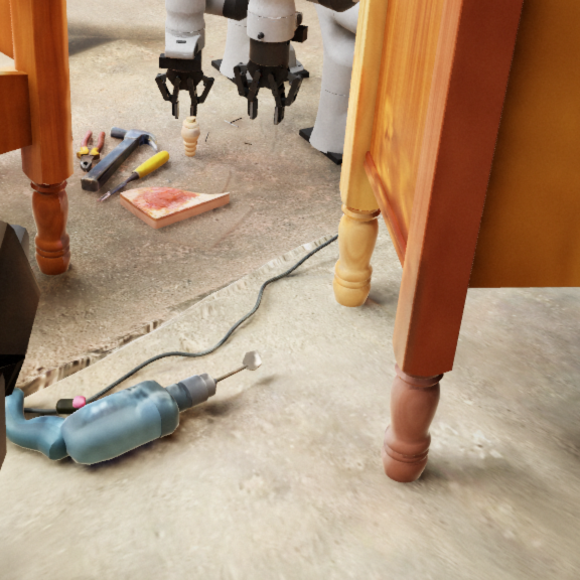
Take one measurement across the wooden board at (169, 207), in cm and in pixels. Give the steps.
True size ≈ 18.6 cm
Edge pixels: (125, 207), (215, 207)
Apparent size = 215 − 125 = 90 px
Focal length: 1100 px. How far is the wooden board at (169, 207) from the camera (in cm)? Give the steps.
Depth = focal length × true size ÷ apparent size = 1100 × 18.6 ÷ 90 = 227.3 cm
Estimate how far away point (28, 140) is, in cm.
189.1
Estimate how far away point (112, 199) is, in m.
2.31
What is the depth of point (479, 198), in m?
1.28
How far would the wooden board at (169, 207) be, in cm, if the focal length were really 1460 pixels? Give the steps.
Depth = focal length × true size ÷ apparent size = 1460 × 18.6 ÷ 90 = 301.7 cm
